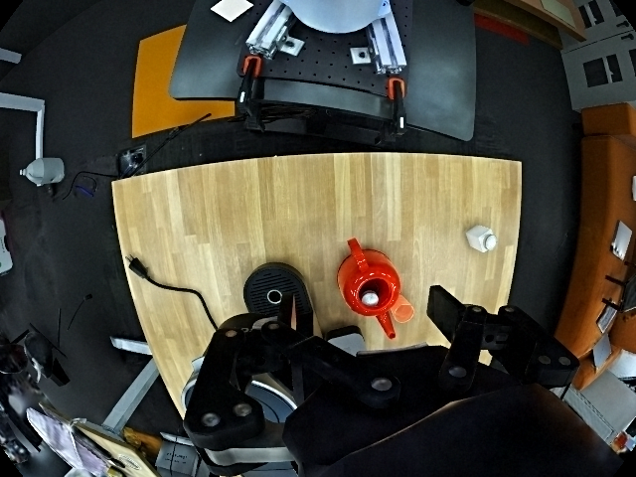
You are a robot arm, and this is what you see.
Prompt: Is the pale rounded cylinder near (38, 175) further back in the scene than the white container near (480, 239)?
[A] No [B] Yes
Response: [B]

Prompt: Along the viewing direction, how far away is the red kettle near (352, 271)?
[A] 41.9 centimeters [B] 201.4 centimeters [C] 119.3 centimeters [D] 70.7 centimeters
Response: [A]

Prompt: In this picture, how far from the camera is the white card near (234, 6)?
[A] 35.0 centimeters [B] 49.6 centimeters [C] 70.3 centimeters
Response: [A]

Prompt: In this picture, how far from the camera is the spot at pixel (329, 84)?
[A] 349.6 centimeters [B] 169.3 centimeters [C] 39.7 centimeters [D] 82.0 centimeters
Response: [C]

Prompt: What's the depth of the spot at pixel (253, 204) in this frame?
[A] 85.9 centimeters [B] 45.7 centimeters
Response: [B]

